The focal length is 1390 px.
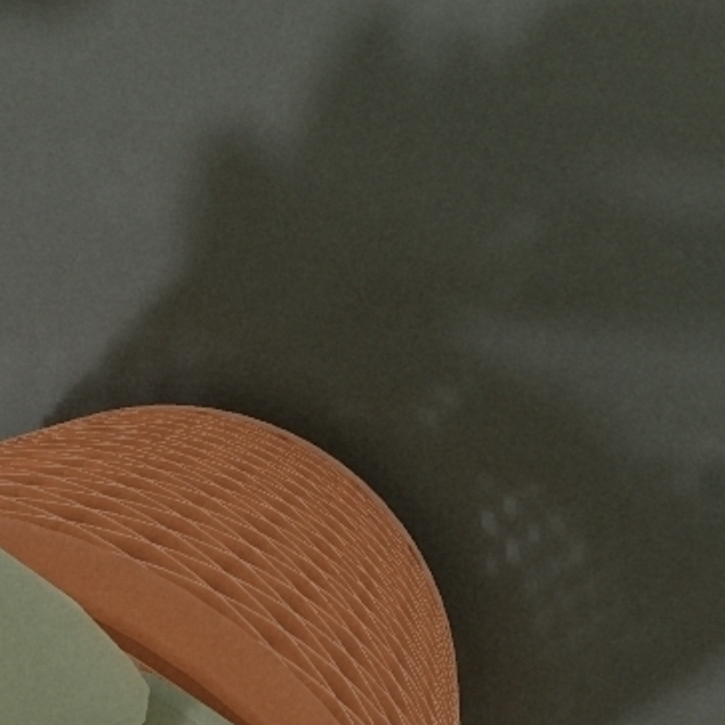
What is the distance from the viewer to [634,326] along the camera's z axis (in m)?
0.201

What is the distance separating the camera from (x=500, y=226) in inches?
7.95

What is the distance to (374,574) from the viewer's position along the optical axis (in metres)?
0.159

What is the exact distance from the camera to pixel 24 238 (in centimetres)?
20.8

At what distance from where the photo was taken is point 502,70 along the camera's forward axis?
200 millimetres

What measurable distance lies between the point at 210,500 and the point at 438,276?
74 mm

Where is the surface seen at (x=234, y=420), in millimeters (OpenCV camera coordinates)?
(-17, 8, 192)

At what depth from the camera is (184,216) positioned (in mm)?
206

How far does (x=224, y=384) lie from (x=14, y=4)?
64 mm

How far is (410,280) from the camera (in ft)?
0.669

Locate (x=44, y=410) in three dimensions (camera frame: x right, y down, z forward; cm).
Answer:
(-4.7, 0.7, 21.0)

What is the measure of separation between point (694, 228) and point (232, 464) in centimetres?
7.9

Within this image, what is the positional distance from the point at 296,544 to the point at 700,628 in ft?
0.281

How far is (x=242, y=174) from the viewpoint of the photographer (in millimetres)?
205

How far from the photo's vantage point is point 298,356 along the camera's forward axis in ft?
0.676

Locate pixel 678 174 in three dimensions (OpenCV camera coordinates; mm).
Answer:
(46, -27, 199)
